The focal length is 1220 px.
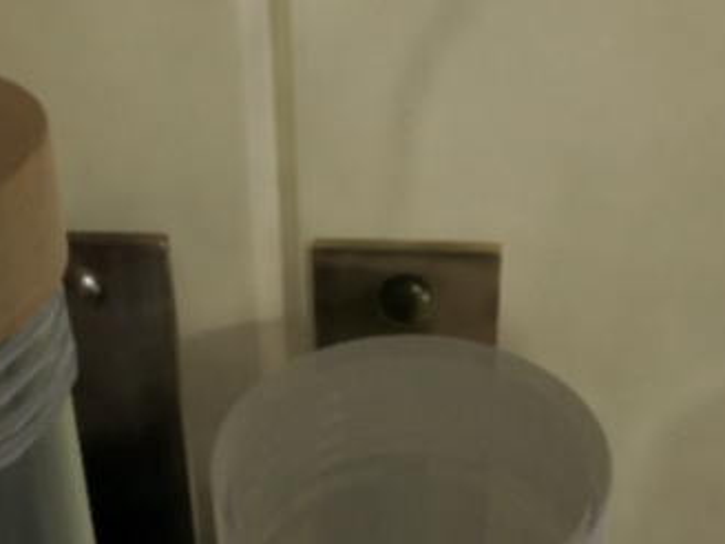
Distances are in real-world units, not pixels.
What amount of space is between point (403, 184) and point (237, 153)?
0.074ft

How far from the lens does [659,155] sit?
0.16 meters

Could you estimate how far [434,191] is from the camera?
0.535 ft

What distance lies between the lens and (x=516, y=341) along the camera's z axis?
17.5cm

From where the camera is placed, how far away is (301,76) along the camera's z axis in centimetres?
15.6

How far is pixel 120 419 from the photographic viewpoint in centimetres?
18.4

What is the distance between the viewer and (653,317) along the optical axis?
171 mm

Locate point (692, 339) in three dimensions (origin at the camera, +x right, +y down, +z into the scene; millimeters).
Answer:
(46, 9, 173)

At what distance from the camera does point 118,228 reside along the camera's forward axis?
17.0 centimetres

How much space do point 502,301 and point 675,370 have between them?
0.03m

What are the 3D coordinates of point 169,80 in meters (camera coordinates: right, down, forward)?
(-0.025, -0.025, 0.158)

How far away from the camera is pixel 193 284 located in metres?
0.17

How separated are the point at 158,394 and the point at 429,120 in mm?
59

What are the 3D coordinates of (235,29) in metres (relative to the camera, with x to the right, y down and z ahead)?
(-0.016, -0.031, 0.153)

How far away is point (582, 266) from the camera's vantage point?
16.8 cm

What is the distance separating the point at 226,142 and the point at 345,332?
0.03 metres
